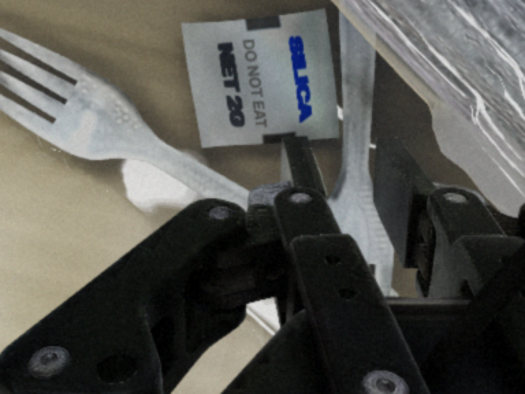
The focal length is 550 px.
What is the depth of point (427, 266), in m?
0.127
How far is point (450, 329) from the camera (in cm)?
7.3
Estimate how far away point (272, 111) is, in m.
0.167
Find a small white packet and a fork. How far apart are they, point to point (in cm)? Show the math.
Small white packet: at (291, 71), depth ≈ 16.6 cm
Fork: at (116, 125), depth ≈ 17.0 cm
Offset in the image plane ≈ 5.6 cm
Depth offset = 17.0 - 16.6 = 0.4 cm
Total distance = √(offset in the image plane² + depth offset²) = √(5.6² + 0.4²) = 5.6 cm
